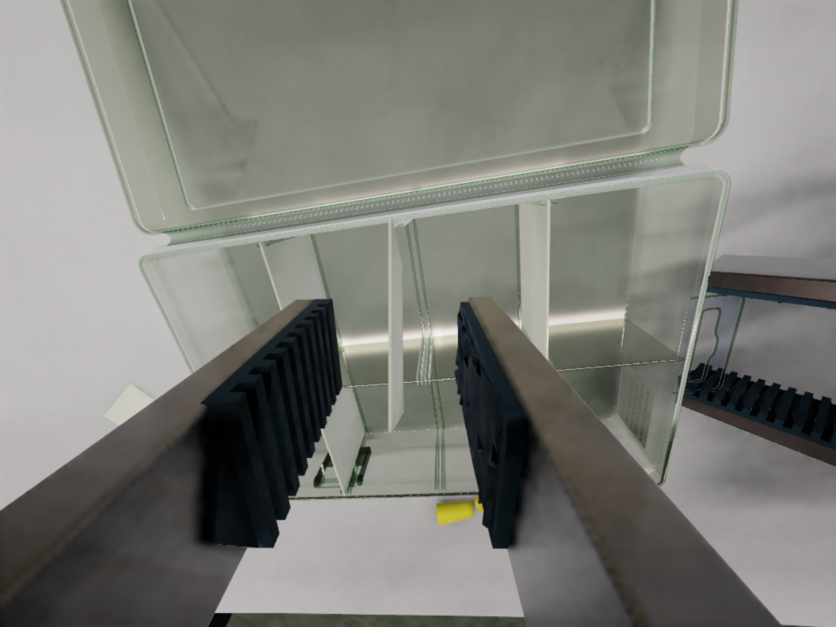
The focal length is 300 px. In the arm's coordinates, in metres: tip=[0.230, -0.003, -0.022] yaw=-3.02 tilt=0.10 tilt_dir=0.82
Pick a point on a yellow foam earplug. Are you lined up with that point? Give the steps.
Yellow foam earplug: pixel (462, 509)
Going straight down, the gripper lands at: (418, 267)
Gap right in the image ~ 0.026 m
Gap up in the image ~ -0.162 m
Image right, in the arm's axes = (cos(yaw), sin(yaw)) = (cos(-3.02), sin(-3.02)) = (-0.993, -0.121)
Image up, in the arm's axes = (-sin(yaw), cos(yaw)) = (0.121, -0.993)
Move = gap right * image right + gap up * image up = 0.026 * (-0.993, -0.121) + (-0.162) * (0.121, -0.993) = (-0.045, 0.158) m
Target = tip + move = (0.230, -0.003) + (-0.045, 0.158) = (0.185, 0.155) m
Distance to move = sqrt((-0.045)**2 + 0.158**2) = 0.164 m
Lined up (within 0.02 m)? 0.164 >= 0.02, so no
